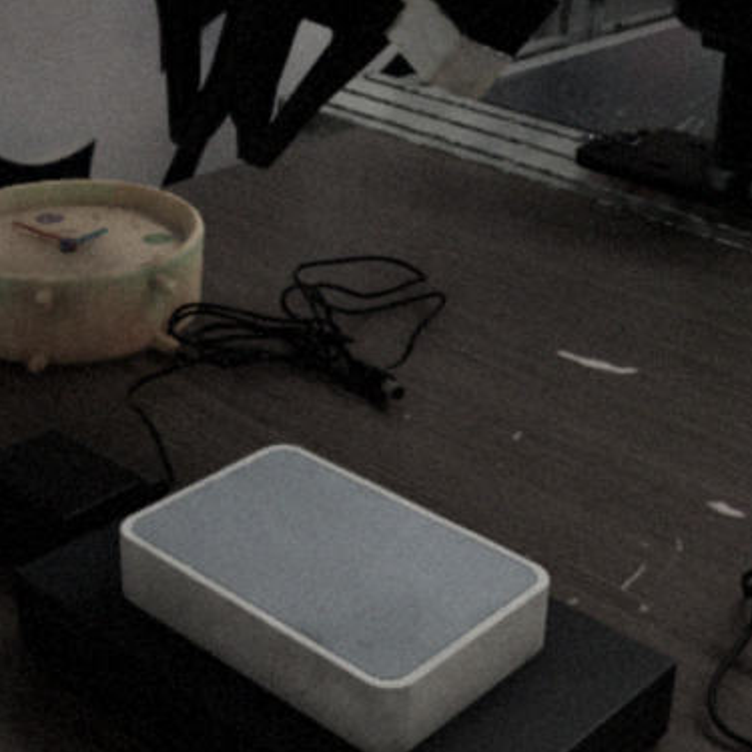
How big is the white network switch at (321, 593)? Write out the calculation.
True size ≈ 10.8 cm
Edge pixels: (148, 507), (497, 681)
Apparent size = √((497 - 148)² + (681 - 507)²) = 390 px
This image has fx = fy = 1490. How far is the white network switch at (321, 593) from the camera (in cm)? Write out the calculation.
Distance = focal length · true size / apparent size = 1490 · 10.8 / 390 = 41.3 cm
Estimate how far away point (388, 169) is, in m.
0.825
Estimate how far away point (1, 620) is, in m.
0.451
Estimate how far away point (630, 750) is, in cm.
38.9
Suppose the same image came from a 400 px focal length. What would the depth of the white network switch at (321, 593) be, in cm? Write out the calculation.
Distance = focal length · true size / apparent size = 400 · 10.8 / 390 = 11.1 cm
